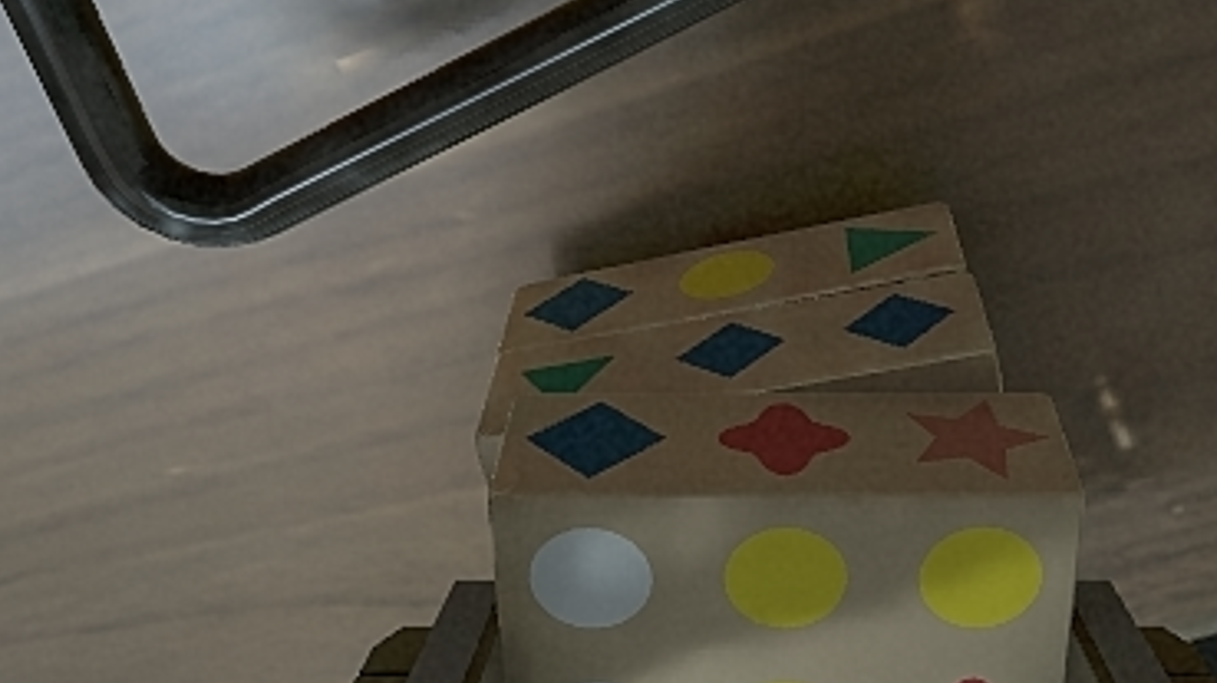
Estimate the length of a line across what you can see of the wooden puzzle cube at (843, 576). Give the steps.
Actual size ≈ 5.6 cm
Edge pixels: (498, 611), (1077, 553)
Size in the image = √((1077 − 498)² + (611 − 553)²) = 582 px
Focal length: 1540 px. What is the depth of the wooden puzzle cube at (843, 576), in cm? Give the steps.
Distance = focal length × actual size ÷ size in the image = 1540 × 5.6 ÷ 582 = 14.8 cm
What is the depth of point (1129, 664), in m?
0.142
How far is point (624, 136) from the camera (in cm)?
19.8
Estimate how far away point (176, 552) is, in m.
0.225
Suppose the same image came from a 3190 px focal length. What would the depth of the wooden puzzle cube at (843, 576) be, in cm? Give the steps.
Distance = focal length × actual size ÷ size in the image = 3190 × 5.6 ÷ 582 = 30.7 cm
